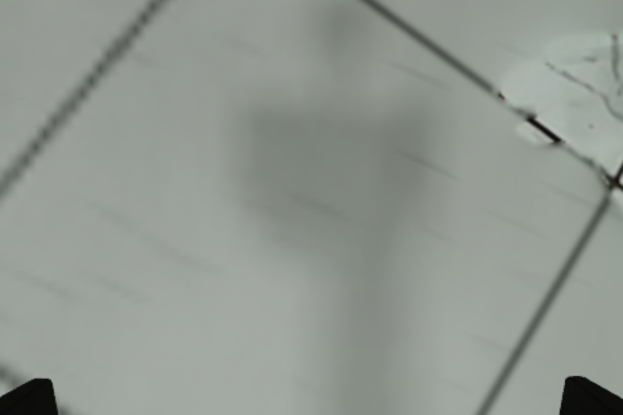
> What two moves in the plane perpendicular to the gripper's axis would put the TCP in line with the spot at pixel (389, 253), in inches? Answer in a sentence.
In the gripper's own frame, pointing the fingers straight at the spot at pixel (389, 253) calls for a shift of 2.2 inches right and 6.4 inches down.
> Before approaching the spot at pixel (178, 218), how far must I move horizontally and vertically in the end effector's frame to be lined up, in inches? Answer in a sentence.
The in-plane displacement from the gripper axis to the spot at pixel (178, 218) amounts to 4.1 inches left and 5.1 inches down.
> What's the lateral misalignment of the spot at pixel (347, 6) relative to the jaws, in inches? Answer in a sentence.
The lateral shift required before the jaws line up with the spot at pixel (347, 6) is 1.0 inches right.
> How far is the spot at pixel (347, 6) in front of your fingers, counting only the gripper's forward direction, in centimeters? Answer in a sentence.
Projected onto the approach axis, the distance from the fingertips to the spot at pixel (347, 6) comes to 44.5 centimeters.
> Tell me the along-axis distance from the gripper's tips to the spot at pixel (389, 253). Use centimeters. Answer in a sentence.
For the fingertips to be even with the spot at pixel (389, 253), the arm must advance 34.5 centimeters.
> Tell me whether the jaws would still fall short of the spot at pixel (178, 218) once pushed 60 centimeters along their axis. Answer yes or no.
No
